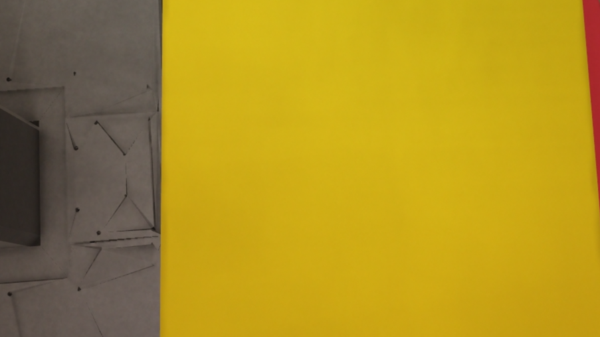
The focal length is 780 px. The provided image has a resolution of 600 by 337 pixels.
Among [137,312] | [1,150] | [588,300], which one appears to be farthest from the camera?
[137,312]

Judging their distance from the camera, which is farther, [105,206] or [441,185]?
[105,206]

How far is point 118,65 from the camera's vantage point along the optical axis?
0.774 metres

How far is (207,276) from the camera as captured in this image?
0.440 feet

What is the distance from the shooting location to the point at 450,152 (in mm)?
135

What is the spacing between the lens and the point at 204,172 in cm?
13.7

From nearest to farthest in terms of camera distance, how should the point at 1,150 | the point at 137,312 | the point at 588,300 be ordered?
1. the point at 588,300
2. the point at 1,150
3. the point at 137,312

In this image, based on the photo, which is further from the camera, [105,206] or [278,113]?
[105,206]

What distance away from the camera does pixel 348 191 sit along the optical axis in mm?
135

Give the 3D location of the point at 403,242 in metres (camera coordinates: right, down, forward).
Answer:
(0.018, 0.013, 0.133)

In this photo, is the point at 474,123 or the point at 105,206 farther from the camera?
the point at 105,206

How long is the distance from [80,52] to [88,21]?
32 mm

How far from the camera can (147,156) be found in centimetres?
75.6

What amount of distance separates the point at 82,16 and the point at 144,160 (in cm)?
16.0

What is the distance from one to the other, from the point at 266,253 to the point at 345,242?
1.4cm

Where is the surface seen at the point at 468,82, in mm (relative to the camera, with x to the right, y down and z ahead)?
(30, -15, 137)

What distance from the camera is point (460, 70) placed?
13.7 cm

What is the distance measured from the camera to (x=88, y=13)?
78.4cm

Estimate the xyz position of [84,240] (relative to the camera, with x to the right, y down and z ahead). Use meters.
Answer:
(-0.203, 0.068, 0.744)

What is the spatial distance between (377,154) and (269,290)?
3.0cm

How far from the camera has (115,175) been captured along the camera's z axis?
75.3cm

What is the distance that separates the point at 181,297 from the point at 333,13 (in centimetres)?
5.7

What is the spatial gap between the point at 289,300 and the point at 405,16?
2.13 inches
